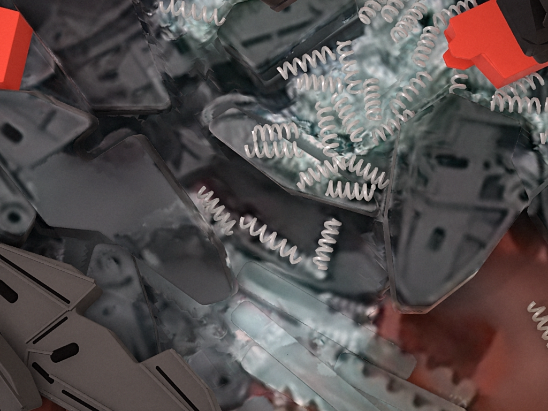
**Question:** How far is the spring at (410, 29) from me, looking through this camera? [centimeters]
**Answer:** 46.7 cm

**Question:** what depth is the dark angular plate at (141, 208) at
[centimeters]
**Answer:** 45.1 cm

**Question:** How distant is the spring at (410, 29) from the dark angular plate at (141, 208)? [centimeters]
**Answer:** 12.4 cm

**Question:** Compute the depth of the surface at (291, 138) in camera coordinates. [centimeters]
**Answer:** 47.2 cm

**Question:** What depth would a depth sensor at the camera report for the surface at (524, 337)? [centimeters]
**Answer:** 45.7 cm

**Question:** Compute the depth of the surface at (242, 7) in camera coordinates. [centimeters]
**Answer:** 47.4 cm

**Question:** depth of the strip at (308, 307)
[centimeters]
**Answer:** 46.3 cm

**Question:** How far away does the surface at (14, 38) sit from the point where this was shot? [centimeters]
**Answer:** 46.8 cm

